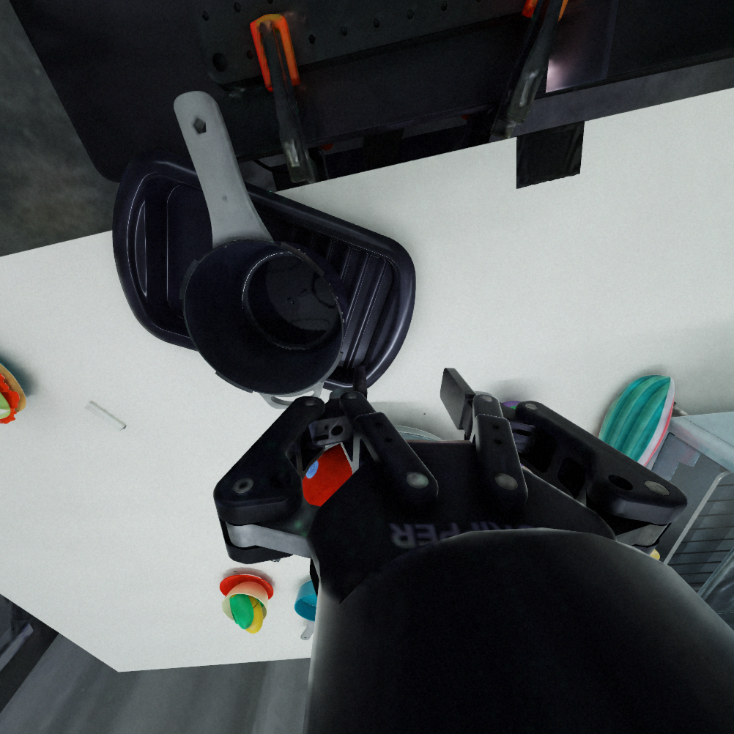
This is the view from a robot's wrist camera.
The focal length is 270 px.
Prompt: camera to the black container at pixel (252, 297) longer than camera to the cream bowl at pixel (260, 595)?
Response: No

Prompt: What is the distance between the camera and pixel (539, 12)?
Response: ~0.196m

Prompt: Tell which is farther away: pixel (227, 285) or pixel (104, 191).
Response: Pixel (104, 191)

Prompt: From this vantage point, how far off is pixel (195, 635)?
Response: ~0.593m

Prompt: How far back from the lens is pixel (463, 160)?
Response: ~0.220m

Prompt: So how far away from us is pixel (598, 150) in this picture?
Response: ~0.216m

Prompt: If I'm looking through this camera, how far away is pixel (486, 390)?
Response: ~0.313m

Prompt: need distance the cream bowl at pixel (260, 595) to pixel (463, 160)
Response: ~0.674m

